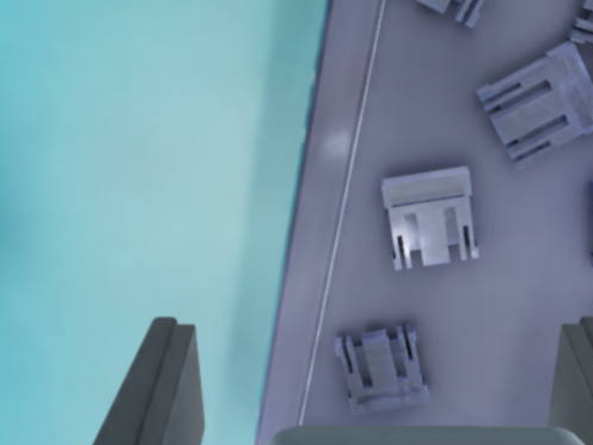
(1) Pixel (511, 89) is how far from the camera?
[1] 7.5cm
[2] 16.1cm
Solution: 2
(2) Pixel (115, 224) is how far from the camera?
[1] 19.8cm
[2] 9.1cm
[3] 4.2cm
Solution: 1
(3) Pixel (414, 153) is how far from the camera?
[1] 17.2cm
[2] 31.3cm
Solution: 1
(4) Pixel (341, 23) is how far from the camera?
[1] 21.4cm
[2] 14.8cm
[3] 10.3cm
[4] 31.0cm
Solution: 2
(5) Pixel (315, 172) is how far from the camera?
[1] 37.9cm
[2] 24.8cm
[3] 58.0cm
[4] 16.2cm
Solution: 4
